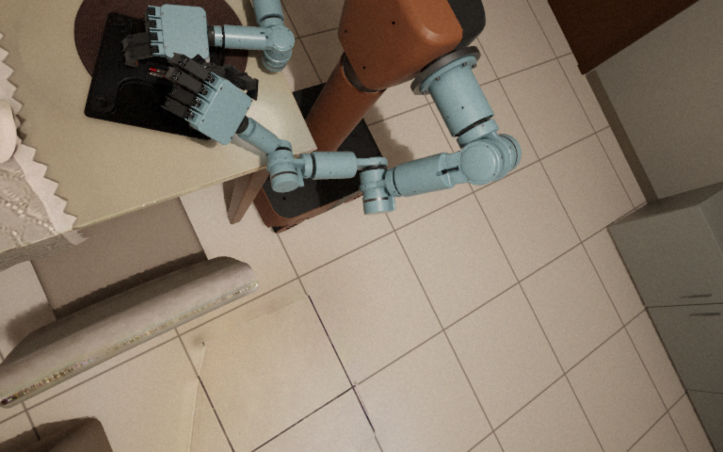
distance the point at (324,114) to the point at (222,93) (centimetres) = 62.6
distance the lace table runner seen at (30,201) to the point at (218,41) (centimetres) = 51.3
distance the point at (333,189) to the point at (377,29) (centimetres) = 85.7
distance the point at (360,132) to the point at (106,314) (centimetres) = 128.6
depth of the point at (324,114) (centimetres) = 143.7
